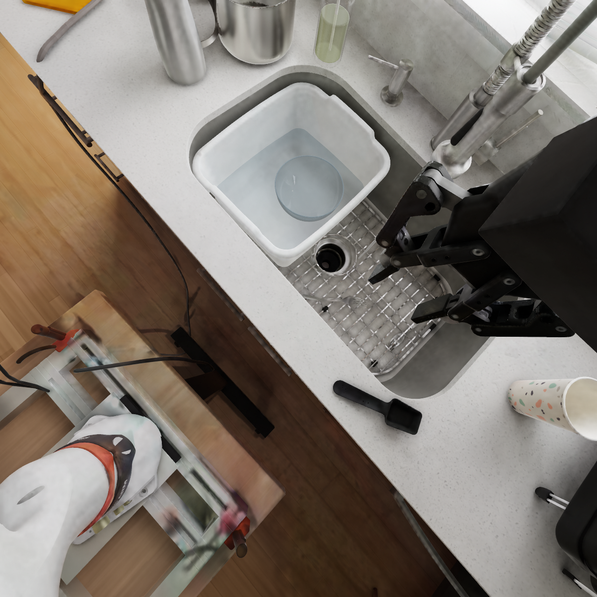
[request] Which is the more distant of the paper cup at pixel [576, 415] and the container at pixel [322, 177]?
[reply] The container
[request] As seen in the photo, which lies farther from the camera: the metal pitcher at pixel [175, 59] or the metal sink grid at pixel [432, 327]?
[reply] The metal sink grid
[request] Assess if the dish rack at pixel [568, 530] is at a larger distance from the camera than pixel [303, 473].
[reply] Nope
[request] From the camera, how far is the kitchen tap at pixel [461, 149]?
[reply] 34.5 centimeters
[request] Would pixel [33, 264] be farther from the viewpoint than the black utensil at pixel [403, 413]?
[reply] Yep
